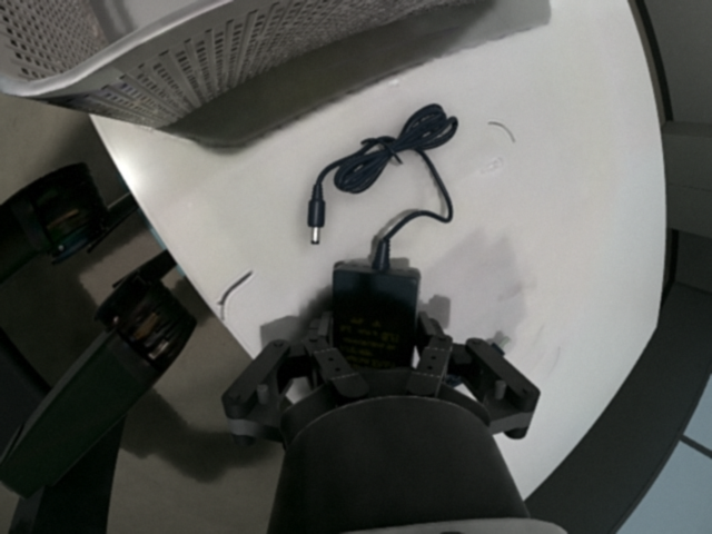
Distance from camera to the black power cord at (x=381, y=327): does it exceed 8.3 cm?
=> yes
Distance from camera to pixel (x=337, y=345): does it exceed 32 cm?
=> no
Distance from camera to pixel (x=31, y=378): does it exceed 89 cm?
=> no
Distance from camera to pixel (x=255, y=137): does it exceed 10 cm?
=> yes
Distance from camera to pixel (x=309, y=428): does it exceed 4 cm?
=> yes
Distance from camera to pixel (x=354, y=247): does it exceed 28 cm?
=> no
